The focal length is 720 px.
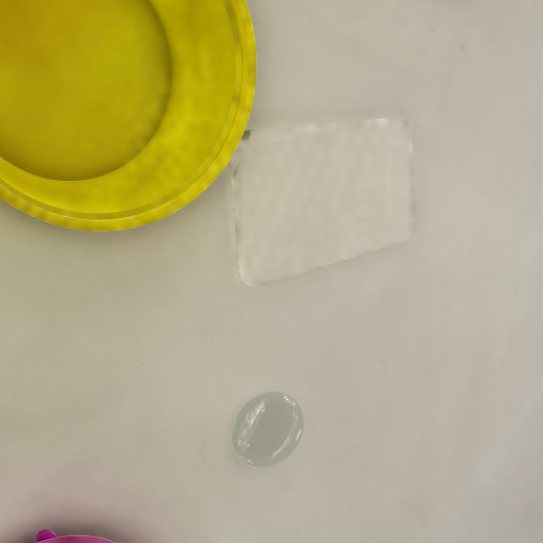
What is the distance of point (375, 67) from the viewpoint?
191mm

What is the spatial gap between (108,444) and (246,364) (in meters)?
0.041

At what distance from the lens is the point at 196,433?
18.8 centimetres

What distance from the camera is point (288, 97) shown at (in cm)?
18.1

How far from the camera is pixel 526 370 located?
9.66 inches

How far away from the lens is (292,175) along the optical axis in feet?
0.602

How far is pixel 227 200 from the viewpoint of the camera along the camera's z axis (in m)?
0.178

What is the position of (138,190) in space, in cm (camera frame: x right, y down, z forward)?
(-2.7, -1.6, 14.6)

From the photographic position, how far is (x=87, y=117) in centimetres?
15.3

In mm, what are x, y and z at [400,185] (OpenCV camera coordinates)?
(35, -24, 201)

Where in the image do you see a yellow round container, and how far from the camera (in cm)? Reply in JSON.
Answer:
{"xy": [115, 82], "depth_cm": 15.4}

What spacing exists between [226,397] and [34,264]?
0.203 feet

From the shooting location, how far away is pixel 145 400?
0.179 m
